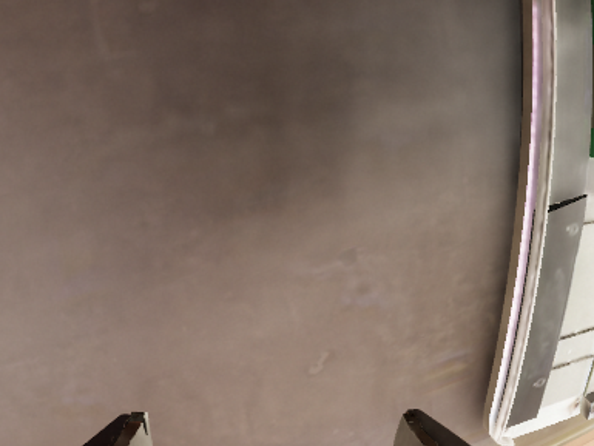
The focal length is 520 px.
- Lateral shift needed to align the end effector with the spot at pixel [219, 445]? Tell me briefly.
- Something like 1.5 cm to the left.
- Estimate the distance from the camera to the spot at pixel [161, 43]. Tell me briefly.
- Maybe 12.0 cm.
- Shift the hand to face the spot at pixel [161, 43]: how much over and up or down? Tell me briefly.
- Just 2.7 cm to the left and 6.7 cm up.
- If we only count the gripper's forward direction, how far is the spot at pixel [219, 445] from the fingertips? Answer in a sentence.
- It's 5.6 cm.
